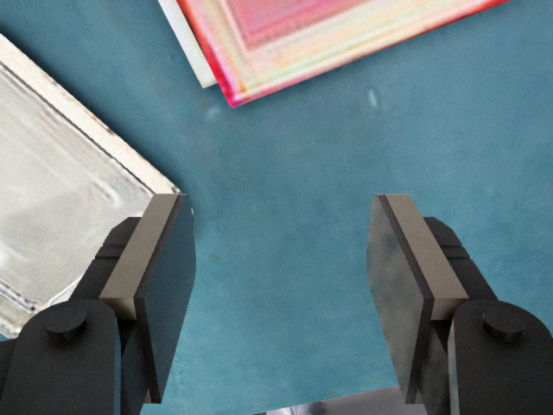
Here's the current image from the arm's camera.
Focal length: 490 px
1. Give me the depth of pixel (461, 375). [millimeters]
57 millimeters
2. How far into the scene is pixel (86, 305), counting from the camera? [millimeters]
68 millimeters
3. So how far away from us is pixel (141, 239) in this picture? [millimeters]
85 millimeters
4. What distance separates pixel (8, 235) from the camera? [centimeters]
33.3 centimeters
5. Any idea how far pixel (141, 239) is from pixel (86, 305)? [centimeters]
1.9 centimeters
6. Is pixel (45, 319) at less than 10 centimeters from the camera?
yes
